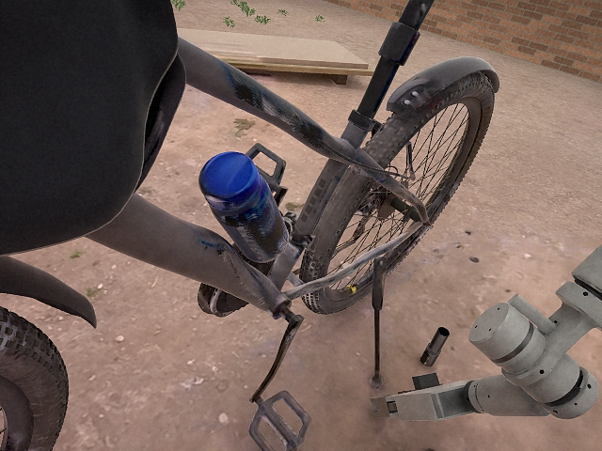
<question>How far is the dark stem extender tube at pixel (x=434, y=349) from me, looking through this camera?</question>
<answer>Around 92.2 cm.</answer>
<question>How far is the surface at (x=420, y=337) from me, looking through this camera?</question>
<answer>Around 103.1 cm.</answer>
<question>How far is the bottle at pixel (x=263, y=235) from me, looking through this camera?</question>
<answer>Around 45.5 cm.</answer>
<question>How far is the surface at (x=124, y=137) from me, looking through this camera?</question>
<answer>Around 20.9 cm.</answer>
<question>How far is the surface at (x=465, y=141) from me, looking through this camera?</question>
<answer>Around 98.6 cm.</answer>
